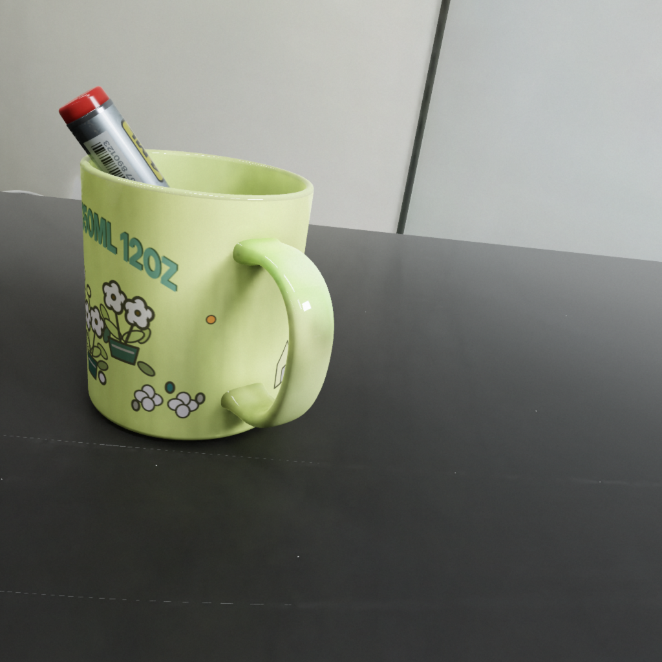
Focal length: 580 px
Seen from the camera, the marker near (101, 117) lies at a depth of 19.6 centimeters.
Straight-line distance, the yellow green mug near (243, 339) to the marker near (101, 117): 8.9 centimeters.
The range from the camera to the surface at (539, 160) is 95.3 centimeters.
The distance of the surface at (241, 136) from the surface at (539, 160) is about 64.6 centimeters.
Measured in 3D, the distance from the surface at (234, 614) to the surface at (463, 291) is 33.7 centimeters.
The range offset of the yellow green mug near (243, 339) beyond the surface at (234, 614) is 5.5 centimeters.
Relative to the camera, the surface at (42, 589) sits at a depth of 15.5 centimeters.
